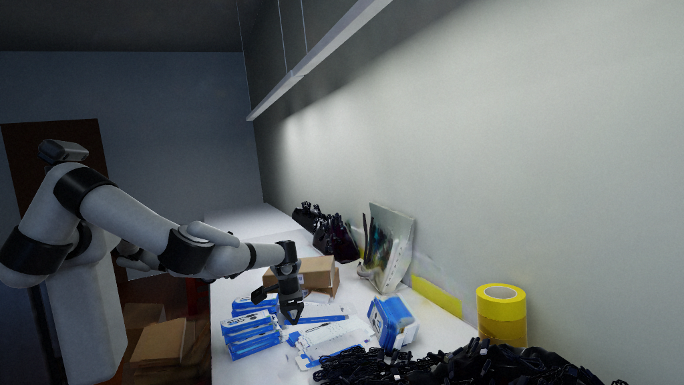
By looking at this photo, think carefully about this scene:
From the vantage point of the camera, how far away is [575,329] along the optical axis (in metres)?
0.791

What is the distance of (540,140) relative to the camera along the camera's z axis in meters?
0.804

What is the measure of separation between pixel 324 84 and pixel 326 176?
572 millimetres

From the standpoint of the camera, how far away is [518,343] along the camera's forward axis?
854 mm

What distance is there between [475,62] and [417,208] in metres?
0.564

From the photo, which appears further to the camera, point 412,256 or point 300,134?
point 300,134

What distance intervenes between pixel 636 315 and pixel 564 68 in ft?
1.692

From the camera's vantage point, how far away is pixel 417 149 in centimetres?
126.6

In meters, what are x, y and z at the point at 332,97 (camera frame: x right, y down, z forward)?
(-0.051, -0.535, 1.949)

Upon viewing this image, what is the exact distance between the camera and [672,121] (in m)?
0.577

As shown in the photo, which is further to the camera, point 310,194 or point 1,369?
point 310,194

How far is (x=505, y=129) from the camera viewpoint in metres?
0.889

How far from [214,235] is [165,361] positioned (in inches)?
39.24

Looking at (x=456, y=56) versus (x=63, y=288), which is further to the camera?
(x=456, y=56)

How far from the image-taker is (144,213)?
64.1 cm

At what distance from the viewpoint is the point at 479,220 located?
1.022 metres

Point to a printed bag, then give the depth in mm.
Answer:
(381,263), 1515 mm

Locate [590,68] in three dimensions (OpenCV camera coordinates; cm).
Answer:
(49.3, -24.5, 68.2)
